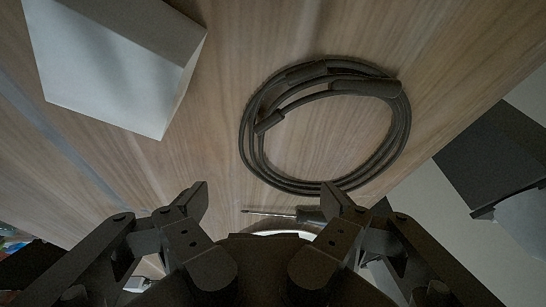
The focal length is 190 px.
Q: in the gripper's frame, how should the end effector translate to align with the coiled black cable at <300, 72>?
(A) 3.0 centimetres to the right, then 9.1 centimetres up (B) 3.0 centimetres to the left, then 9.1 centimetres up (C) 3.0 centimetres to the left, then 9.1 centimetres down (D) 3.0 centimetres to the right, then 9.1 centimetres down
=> (A)
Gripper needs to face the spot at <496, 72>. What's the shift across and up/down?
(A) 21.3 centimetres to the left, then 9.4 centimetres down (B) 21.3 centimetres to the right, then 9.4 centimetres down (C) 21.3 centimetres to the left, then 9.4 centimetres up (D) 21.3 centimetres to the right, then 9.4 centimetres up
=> (D)
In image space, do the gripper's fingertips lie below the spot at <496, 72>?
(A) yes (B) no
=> (A)
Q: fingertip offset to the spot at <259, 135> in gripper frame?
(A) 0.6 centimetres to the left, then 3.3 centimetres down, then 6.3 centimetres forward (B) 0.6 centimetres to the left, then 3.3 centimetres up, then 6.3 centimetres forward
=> (B)
